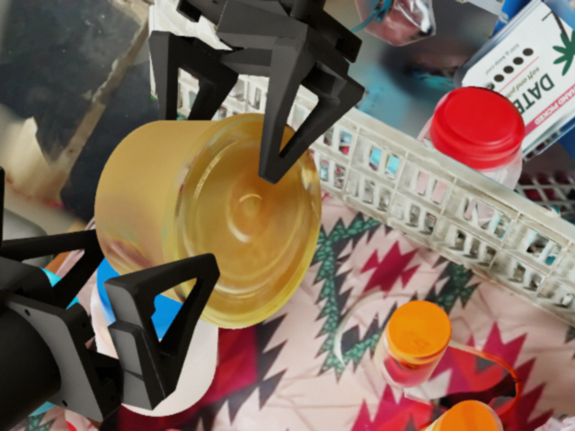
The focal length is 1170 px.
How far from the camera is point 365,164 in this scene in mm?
975

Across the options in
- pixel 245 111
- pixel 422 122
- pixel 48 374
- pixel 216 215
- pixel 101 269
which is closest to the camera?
pixel 48 374

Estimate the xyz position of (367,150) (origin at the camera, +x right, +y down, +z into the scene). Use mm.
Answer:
(65, -53, 957)

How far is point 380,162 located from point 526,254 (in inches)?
5.53

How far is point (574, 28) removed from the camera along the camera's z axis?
38.23 inches

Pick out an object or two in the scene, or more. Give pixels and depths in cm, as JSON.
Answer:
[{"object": "small orange-lidded jar", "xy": [393, 373], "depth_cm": 93.0}]

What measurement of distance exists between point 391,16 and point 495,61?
0.333 ft

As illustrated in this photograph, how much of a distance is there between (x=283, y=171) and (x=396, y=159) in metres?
0.394

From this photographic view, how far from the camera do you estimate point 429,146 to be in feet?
3.009

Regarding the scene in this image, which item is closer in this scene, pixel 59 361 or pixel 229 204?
pixel 59 361

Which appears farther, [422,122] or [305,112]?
[422,122]

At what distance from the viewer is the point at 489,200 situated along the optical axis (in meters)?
0.917

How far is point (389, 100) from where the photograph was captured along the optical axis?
1.081 m

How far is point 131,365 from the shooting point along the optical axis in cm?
58.1

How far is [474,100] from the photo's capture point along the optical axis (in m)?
0.960

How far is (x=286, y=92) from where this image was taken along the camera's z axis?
0.647 m

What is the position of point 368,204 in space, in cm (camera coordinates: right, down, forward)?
(7.1, -1.0, 101.9)

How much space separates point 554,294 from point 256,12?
43.4 centimetres
